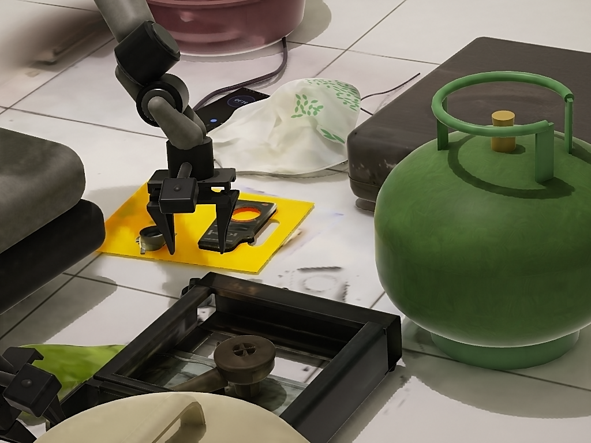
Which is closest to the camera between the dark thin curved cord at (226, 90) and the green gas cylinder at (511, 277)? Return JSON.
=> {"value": "green gas cylinder"}
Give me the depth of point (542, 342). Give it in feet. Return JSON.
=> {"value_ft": 6.6}
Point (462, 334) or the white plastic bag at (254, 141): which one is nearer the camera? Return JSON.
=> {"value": "point (462, 334)"}
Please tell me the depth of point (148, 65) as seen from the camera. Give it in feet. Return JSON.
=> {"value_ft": 6.9}
